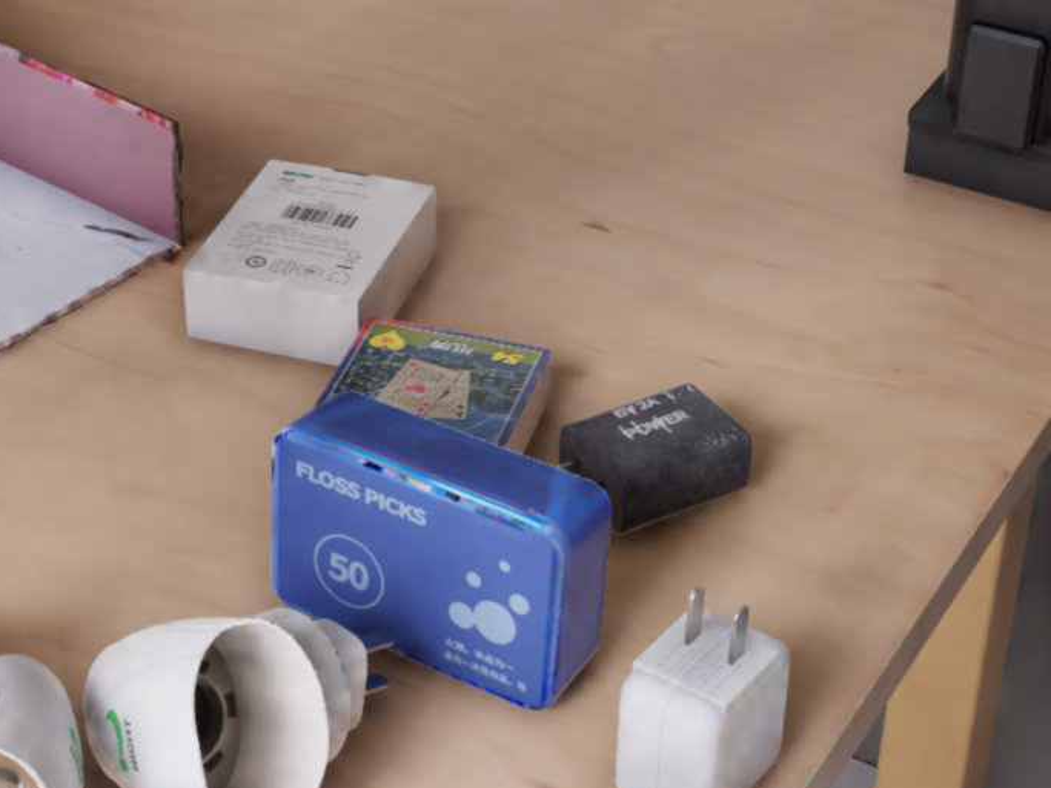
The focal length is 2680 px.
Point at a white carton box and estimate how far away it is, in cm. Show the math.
Pixel: (344, 271)
Edge pixels: (206, 240), (416, 282)
Apparent span = sqrt((416 - 206)**2 + (282 - 240)**2) = 214 px
True span ~ 7.1 cm
Depth = focal length * true span / apparent span = 2680 * 7.1 / 214 = 88.9 cm
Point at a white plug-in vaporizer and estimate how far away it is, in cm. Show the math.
Pixel: (191, 696)
Edge pixels: (86, 680), (342, 745)
Apparent span = sqrt((342 - 86)**2 + (745 - 680)**2) = 264 px
True span ~ 6.6 cm
Depth = focal length * true span / apparent span = 2680 * 6.6 / 264 = 67.0 cm
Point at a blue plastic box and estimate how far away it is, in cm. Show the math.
Pixel: (360, 535)
Edge pixels: (272, 486), (603, 611)
Apparent span = sqrt((603 - 272)**2 + (611 - 486)**2) = 354 px
True span ~ 9.6 cm
Depth = focal length * true span / apparent span = 2680 * 9.6 / 354 = 72.7 cm
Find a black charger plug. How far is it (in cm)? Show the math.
Pixel: (633, 443)
Edge pixels: (634, 401), (676, 514)
Apparent span = sqrt((676 - 634)**2 + (514 - 401)**2) = 121 px
True span ~ 3.7 cm
Depth = focal length * true span / apparent span = 2680 * 3.7 / 121 = 82.0 cm
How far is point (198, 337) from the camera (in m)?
0.855
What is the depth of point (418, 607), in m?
0.715
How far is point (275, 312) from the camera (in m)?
0.839
